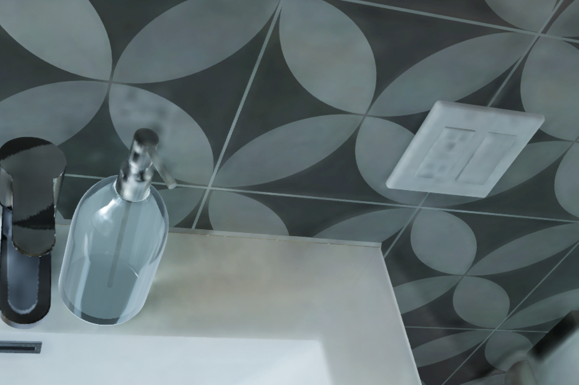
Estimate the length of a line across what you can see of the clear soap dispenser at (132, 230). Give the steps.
True span ≈ 7.5 cm
Edges: (74, 211), (166, 241)
Span in the image = √((166 − 74)² + (241 − 211)²) = 97 px
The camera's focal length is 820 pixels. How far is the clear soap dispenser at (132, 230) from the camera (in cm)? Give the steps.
Distance = focal length × true span ÷ span in the image = 820 × 7.5 ÷ 97 = 63.4 cm
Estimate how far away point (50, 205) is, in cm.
58.0
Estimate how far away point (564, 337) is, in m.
1.062
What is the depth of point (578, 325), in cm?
104.1
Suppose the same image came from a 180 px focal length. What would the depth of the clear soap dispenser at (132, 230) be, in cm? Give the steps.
Distance = focal length × true span ÷ span in the image = 180 × 7.5 ÷ 97 = 13.9 cm
